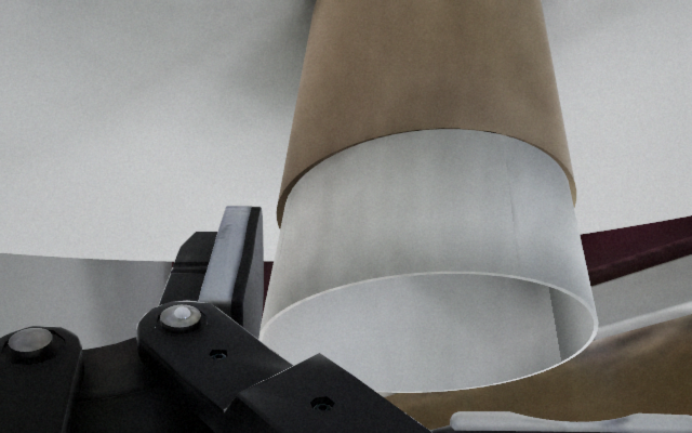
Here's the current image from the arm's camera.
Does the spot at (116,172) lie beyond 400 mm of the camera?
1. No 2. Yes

1

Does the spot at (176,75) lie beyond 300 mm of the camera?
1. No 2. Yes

1

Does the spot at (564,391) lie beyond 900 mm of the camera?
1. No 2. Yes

1

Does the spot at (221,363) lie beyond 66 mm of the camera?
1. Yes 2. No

1

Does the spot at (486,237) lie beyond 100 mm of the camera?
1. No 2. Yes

2

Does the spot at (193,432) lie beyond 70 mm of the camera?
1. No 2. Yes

2

